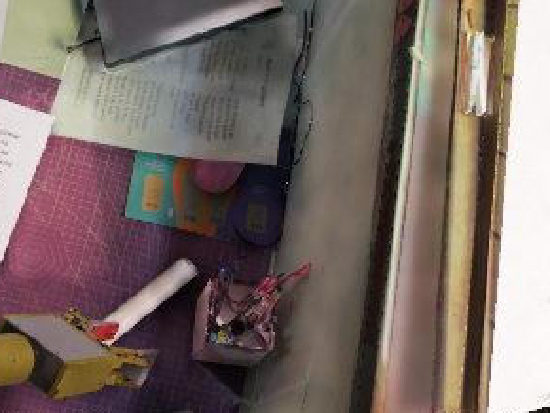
how far away is the pink pen holder located at (264, 343) from the camera in this shot
Report lengths in meters. Answer in a sentence. Answer: The depth of the pink pen holder located at (264, 343) is 1.13 m.
In this picture, how far from the camera is the pink computer mouse located at (217, 173)? Report lengths in meters. Answer in a sentence. Answer: The pink computer mouse located at (217, 173) appears at a camera distance of 1.25 m.
How far back from pixel (61, 336) is pixel (148, 260) along the optical axis? Report lengths in meters. Answer in a sentence. Answer: How much farther pixel (148, 260) is than pixel (61, 336) from the camera: 0.26 m.
